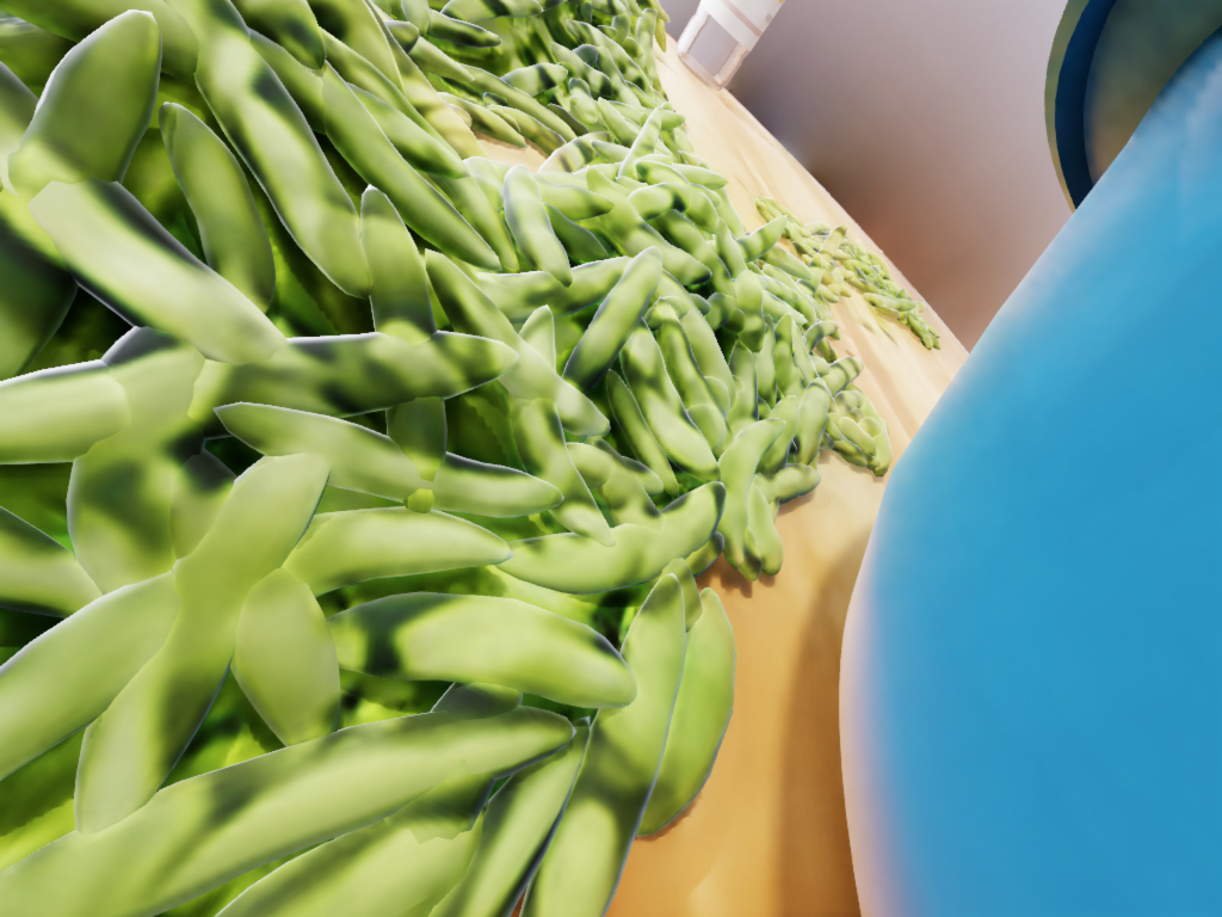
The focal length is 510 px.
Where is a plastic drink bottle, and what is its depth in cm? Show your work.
Pixel: (702, 47)
Edge pixels: (697, 10), (752, 47)
Size in the image = sqrt((752 - 697)**2 + (47 - 10)**2) = 66 px
Actual size ~ 8.0 cm
Depth = focal length * actual size / size in the image = 510 * 8.0 / 66 = 61.8 cm
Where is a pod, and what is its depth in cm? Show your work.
Pixel: (408, 302)
Edge pixels: (376, 188), (408, 342)
Size in the image = sqrt((408 - 376)**2 + (342 - 188)**2) = 157 px
Actual size ~ 2.4 cm
Depth = focal length * actual size / size in the image = 510 * 2.4 / 157 = 7.8 cm
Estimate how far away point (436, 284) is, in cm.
8.0
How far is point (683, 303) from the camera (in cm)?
15.5
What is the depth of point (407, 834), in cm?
5.9
